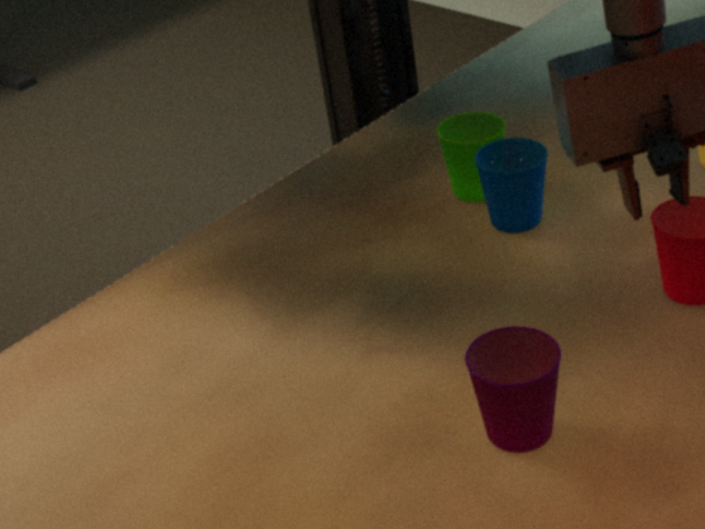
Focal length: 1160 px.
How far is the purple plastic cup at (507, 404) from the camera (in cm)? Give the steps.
Real size ≈ 10.0 cm
Opposite edges: (502, 449), (516, 325)
Size in pixels = √((516 - 502)² + (449 - 325)²) = 125 px
Depth = focal length · real size / size in pixels = 1160 · 10.0 / 125 = 92.8 cm
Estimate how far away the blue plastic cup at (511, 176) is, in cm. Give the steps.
Real size ≈ 10.2 cm
Opposite edges: (511, 137), (511, 233)
Size in pixels = 233 - 137 = 96 px
Depth = focal length · real size / size in pixels = 1160 · 10.2 / 96 = 123.2 cm
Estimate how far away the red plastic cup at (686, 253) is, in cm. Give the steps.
Real size ≈ 10.0 cm
Opposite edges: (677, 301), (698, 197)
Size in pixels = √((698 - 677)² + (301 - 197)²) = 106 px
Depth = focal length · real size / size in pixels = 1160 · 10.0 / 106 = 109.4 cm
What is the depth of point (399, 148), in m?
1.419
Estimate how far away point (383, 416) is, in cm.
99.7
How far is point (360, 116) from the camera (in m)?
1.893
